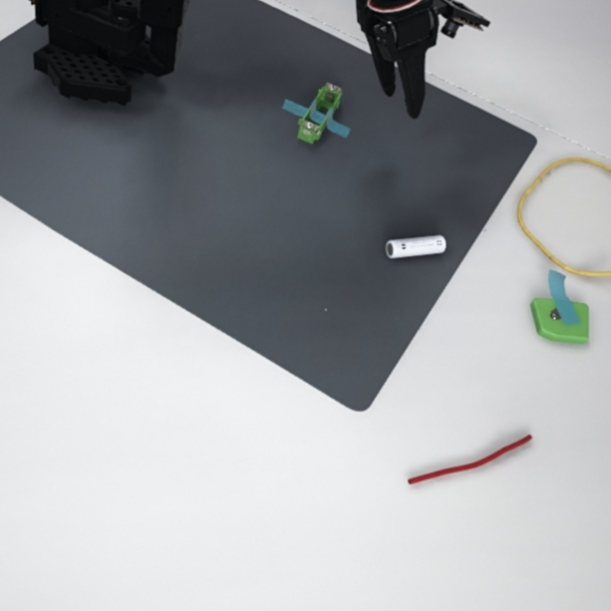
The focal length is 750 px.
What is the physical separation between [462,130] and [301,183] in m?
0.21

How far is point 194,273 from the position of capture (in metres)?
0.56

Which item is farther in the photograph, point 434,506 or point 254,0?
point 254,0

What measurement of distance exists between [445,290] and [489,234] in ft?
0.30

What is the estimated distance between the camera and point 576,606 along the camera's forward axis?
46.1 cm

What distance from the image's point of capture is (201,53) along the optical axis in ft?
2.43

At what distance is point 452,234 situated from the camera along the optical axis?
652 millimetres

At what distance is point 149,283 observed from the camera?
0.54 m

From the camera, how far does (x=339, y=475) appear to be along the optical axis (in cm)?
48.1

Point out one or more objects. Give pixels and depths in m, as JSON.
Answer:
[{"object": "white battery", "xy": [430, 247], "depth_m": 0.618}, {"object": "green battery holder", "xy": [330, 99], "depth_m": 0.728}, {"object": "green block", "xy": [560, 314], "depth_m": 0.608}, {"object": "red cable", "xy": [508, 448], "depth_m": 0.517}]

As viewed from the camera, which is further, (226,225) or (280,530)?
(226,225)

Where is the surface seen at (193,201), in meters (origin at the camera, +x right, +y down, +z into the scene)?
(-0.090, -0.084, 0.608)

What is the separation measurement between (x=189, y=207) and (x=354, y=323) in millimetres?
163

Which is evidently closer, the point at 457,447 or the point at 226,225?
the point at 457,447

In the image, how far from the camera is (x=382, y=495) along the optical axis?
47.9cm

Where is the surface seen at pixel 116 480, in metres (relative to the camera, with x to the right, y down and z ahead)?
(-0.112, 0.104, 0.447)

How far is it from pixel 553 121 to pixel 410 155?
8.02 inches

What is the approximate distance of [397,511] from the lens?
0.47m
